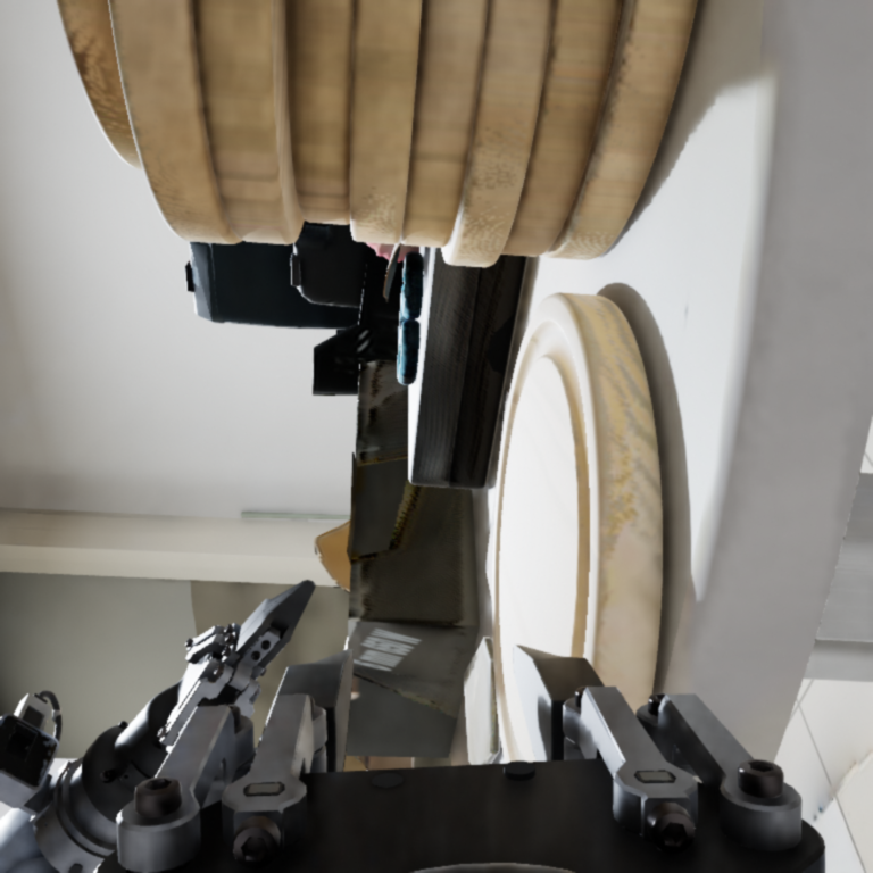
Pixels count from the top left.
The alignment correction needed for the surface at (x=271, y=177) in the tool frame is 46mm left and 131mm up.
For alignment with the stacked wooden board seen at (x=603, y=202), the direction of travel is right.
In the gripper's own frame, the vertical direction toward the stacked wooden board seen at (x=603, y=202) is up.
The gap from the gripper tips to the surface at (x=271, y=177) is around 144mm.
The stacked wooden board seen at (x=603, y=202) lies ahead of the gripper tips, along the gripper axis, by 72mm.
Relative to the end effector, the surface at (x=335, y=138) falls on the left.
